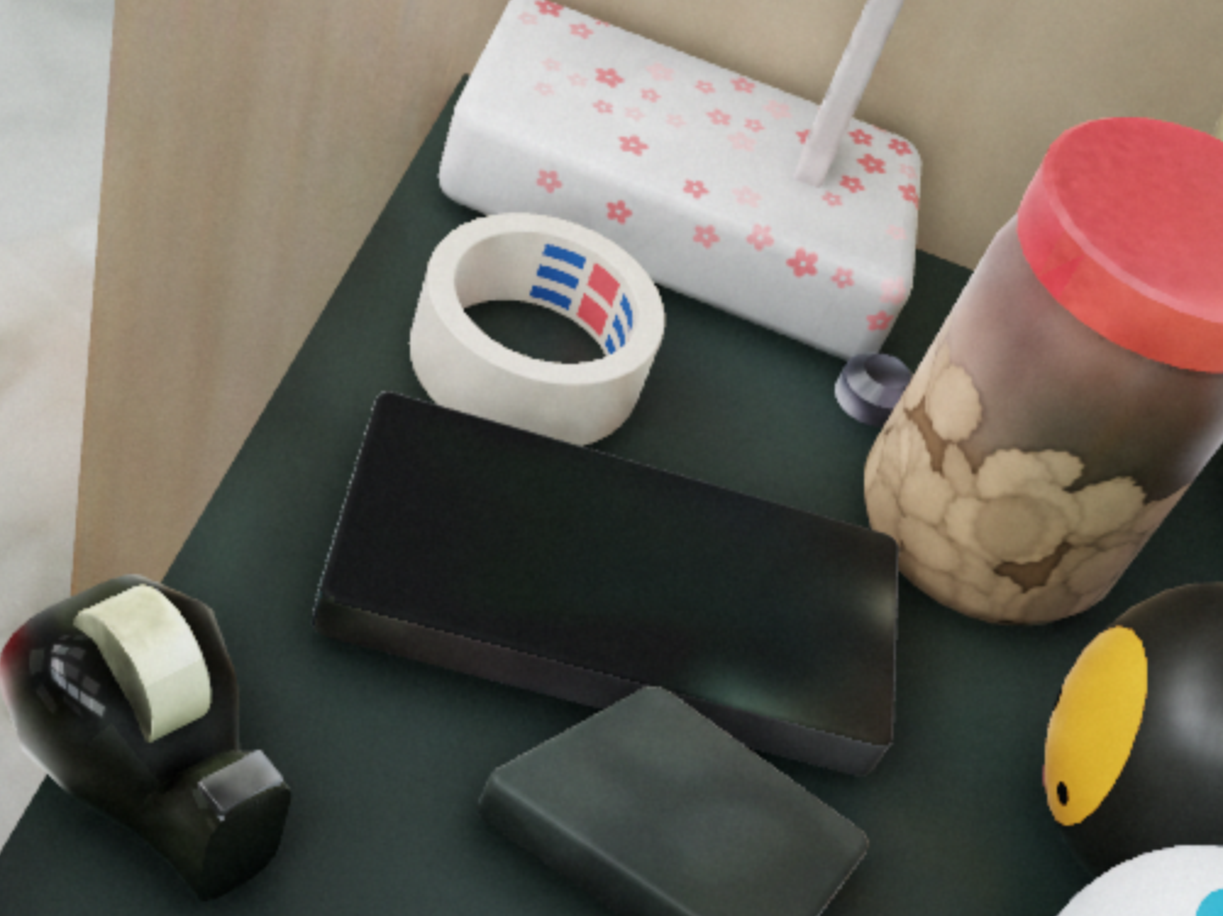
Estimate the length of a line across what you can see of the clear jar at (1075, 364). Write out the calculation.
Actual span ≈ 10.0 cm
Opposite edges: (966, 285), (1207, 460)
Span in pixels = √((1207 - 966)² + (460 - 285)²) = 298 px
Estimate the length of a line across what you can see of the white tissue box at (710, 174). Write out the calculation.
Actual span ≈ 20.1 cm
Opposite edges: (442, 190), (919, 163)
Span in pixels = √((919 - 442)² + (190 - 163)²) = 478 px
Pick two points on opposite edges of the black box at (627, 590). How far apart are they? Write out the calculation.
Actual span ≈ 20.0 cm
Opposite edges: (342, 509), (895, 667)
Span in pixels = √((895 - 342)² + (667 - 509)²) = 575 px
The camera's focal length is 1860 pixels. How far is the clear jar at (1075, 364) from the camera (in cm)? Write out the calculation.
Depth = focal length × actual span / span in pixels = 1860 × 10.0 / 298 = 62.4 cm
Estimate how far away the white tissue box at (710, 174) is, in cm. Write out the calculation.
Depth = focal length × actual span / span in pixels = 1860 × 20.1 / 478 = 78.2 cm
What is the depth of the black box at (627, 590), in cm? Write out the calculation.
Depth = focal length × actual span / span in pixels = 1860 × 20.0 / 575 = 64.7 cm
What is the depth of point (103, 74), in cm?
169.5
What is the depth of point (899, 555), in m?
0.69
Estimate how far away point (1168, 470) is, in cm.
62.7
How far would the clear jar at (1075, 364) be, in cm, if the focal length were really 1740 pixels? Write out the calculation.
Depth = focal length × actual span / span in pixels = 1740 × 10.0 / 298 = 58.4 cm
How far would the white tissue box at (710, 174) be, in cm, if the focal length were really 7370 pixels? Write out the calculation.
Depth = focal length × actual span / span in pixels = 7370 × 20.1 / 478 = 309.9 cm
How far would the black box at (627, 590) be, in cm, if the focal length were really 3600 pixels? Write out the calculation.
Depth = focal length × actual span / span in pixels = 3600 × 20.0 / 575 = 125.2 cm
